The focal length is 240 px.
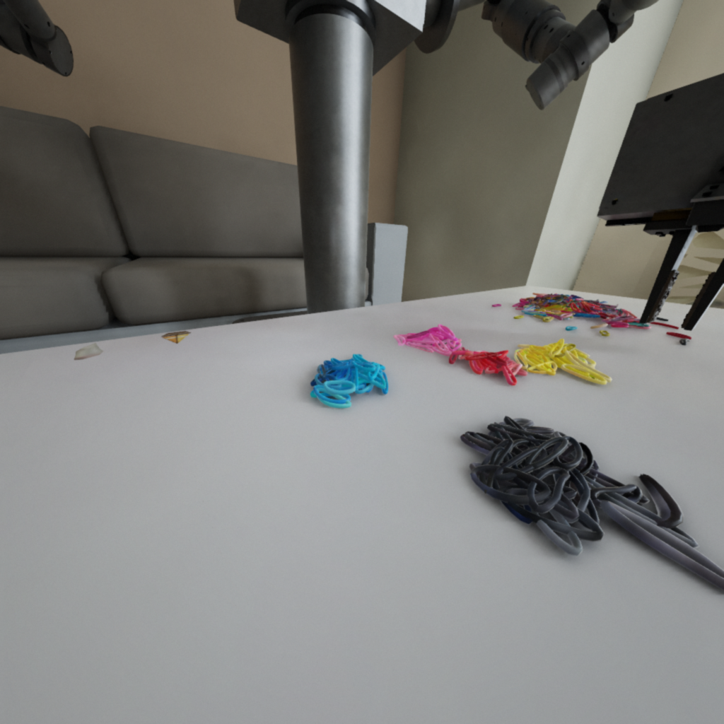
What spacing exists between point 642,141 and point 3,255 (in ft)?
5.40

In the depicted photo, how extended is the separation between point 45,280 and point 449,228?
6.030ft

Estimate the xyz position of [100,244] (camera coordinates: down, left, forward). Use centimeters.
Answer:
(-46.0, 102.7, 96.0)

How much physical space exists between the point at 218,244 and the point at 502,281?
1.53 m

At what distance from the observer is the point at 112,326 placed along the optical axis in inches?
27.03

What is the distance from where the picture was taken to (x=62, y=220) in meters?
0.89

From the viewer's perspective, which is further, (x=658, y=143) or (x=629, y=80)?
(x=629, y=80)

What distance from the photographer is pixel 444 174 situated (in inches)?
62.42

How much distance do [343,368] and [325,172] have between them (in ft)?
1.64

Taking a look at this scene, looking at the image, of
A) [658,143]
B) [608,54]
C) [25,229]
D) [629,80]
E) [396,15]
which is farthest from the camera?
[629,80]

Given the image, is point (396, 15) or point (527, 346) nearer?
point (527, 346)

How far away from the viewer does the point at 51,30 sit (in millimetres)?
365

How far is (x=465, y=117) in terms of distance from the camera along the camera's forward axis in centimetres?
140.4

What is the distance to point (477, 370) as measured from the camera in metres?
0.17

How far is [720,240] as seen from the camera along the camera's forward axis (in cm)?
115.5

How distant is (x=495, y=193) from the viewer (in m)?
1.36

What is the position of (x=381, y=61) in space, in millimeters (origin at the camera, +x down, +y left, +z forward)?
(-653, -42, 530)

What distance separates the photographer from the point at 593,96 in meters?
1.05

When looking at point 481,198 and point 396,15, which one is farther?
point 481,198

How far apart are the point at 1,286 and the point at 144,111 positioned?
1.18 m

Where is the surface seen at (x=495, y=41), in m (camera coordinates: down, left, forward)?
(-1.595, -0.663, 1.214)

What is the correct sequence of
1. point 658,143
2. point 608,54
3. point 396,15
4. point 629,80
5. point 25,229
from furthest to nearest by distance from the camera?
1. point 629,80
2. point 608,54
3. point 25,229
4. point 396,15
5. point 658,143

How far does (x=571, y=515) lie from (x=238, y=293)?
88.2 centimetres
